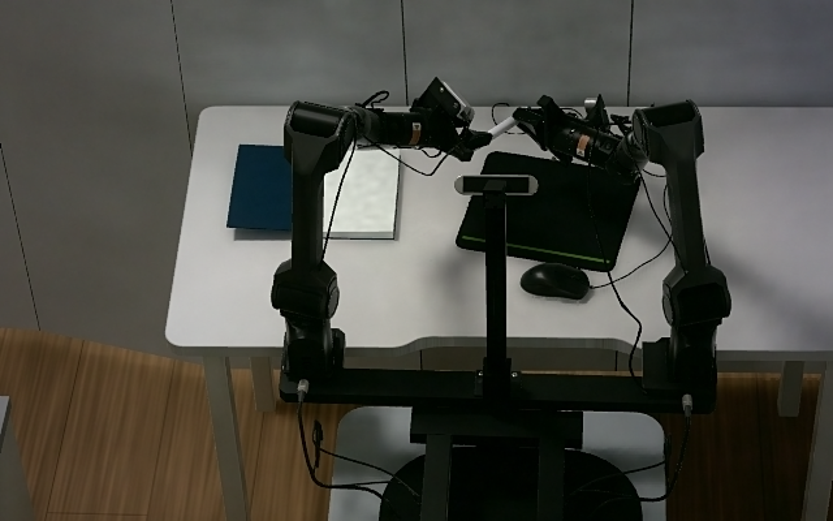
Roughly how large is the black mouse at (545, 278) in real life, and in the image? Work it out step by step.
Physical size ≈ 11.3 cm
Edge pixels: (522, 276), (589, 284)
Apparent size = √((589 - 522)² + (284 - 276)²) = 67 px
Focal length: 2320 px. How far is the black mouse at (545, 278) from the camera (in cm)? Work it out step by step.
Depth = focal length × physical size / apparent size = 2320 × 11.3 / 67 = 391.3 cm
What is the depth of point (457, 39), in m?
4.124
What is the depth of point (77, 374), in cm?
480.0
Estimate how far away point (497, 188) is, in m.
3.393
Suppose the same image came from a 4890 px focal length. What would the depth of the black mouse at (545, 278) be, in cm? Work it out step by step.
Depth = focal length × physical size / apparent size = 4890 × 11.3 / 67 = 824.7 cm
